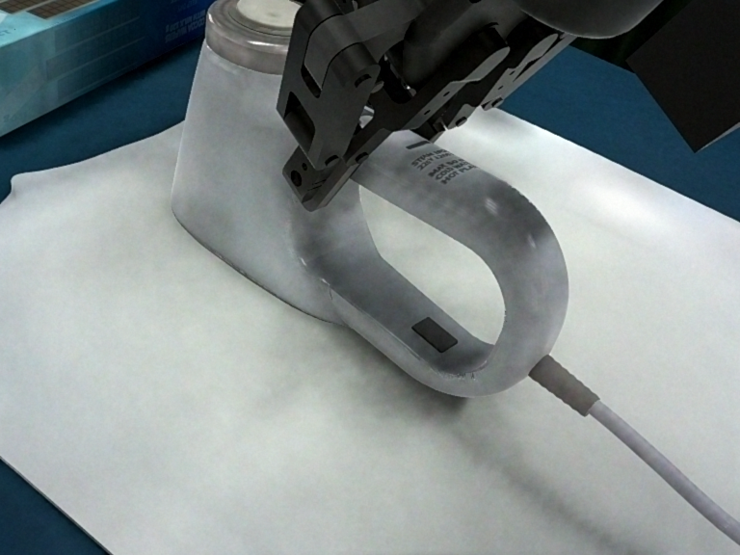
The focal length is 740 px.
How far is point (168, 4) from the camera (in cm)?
46.5
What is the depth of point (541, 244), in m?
0.248
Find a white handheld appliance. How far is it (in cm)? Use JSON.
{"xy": [342, 267], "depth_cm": 32.6}
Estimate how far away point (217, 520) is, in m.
0.248
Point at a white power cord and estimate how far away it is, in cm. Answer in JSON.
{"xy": [621, 428], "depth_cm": 25.4}
